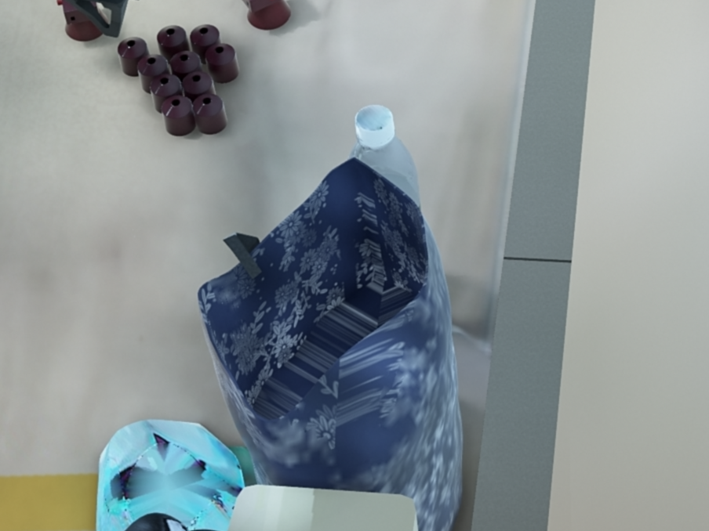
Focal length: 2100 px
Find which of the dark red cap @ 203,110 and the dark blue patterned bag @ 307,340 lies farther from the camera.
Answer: Looks like the dark red cap.
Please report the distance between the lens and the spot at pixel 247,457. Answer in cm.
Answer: Its depth is about 177 centimetres.
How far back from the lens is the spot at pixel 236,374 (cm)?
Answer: The depth is 161 centimetres.
